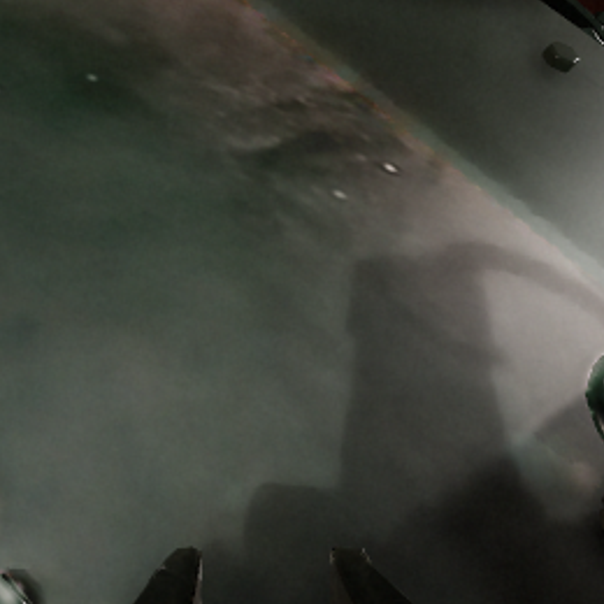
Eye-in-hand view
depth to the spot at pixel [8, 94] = 17 centimetres.
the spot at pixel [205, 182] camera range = 18 centimetres.
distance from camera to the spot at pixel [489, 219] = 22 centimetres.
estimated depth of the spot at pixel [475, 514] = 15 centimetres.
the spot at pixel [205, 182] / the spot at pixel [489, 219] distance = 11 centimetres.
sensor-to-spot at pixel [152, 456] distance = 13 centimetres.
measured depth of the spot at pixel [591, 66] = 31 centimetres.
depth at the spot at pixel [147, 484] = 13 centimetres.
